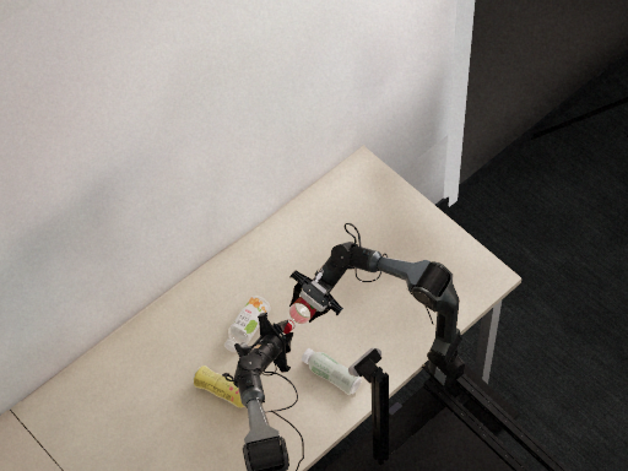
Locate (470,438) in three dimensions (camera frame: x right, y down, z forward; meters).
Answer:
(0.419, 0.544, 2.857)

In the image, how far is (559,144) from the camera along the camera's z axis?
4.340 m

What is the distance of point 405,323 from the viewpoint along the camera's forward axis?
305.3 centimetres

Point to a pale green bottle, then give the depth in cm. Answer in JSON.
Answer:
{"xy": [323, 363], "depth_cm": 292.6}

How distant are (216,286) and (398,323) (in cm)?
55.0

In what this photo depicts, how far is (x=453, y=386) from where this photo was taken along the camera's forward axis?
9.839ft

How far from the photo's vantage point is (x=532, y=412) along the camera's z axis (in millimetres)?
3681

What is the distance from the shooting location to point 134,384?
9.817ft

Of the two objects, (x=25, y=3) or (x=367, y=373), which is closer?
(x=25, y=3)

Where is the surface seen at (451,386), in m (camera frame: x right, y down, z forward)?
(0.388, 0.426, 2.999)

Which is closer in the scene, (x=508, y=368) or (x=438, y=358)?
(x=438, y=358)

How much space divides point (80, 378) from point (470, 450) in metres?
1.104

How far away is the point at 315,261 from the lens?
3189 millimetres

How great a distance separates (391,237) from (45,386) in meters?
1.099

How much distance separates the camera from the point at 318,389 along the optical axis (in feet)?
9.680

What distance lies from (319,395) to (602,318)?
140.1 centimetres

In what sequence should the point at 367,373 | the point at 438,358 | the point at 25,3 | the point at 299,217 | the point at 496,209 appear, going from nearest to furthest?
the point at 25,3 < the point at 367,373 < the point at 438,358 < the point at 299,217 < the point at 496,209

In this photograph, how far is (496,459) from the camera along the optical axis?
2820 mm
